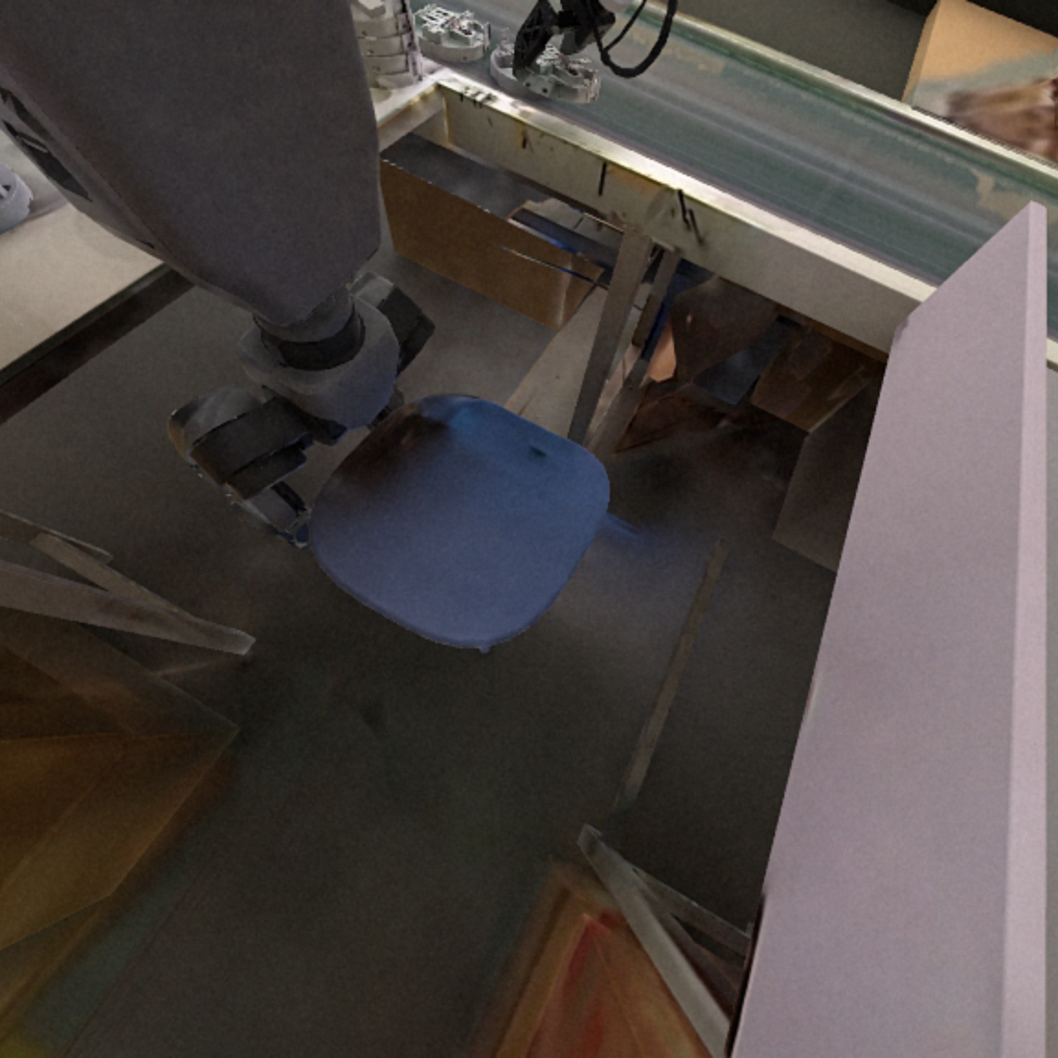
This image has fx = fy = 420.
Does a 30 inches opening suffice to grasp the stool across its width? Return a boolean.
True
